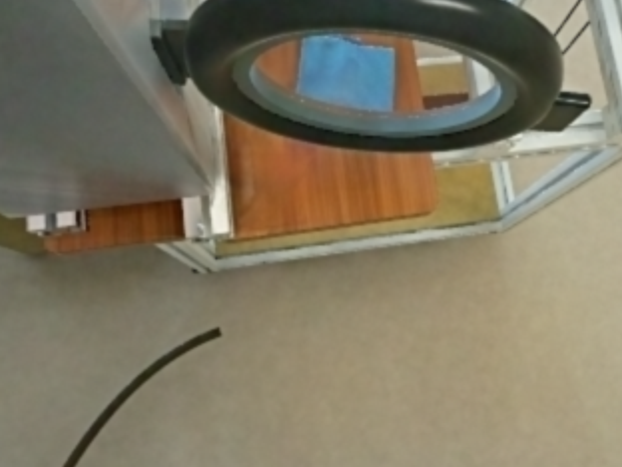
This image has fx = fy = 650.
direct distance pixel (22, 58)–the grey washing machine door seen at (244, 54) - 12.3 cm.
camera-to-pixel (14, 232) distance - 118.3 cm.
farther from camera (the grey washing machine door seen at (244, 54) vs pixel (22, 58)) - The grey washing machine door seen at (244, 54).
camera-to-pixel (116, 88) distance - 35.8 cm.
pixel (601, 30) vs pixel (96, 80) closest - Pixel (96, 80).
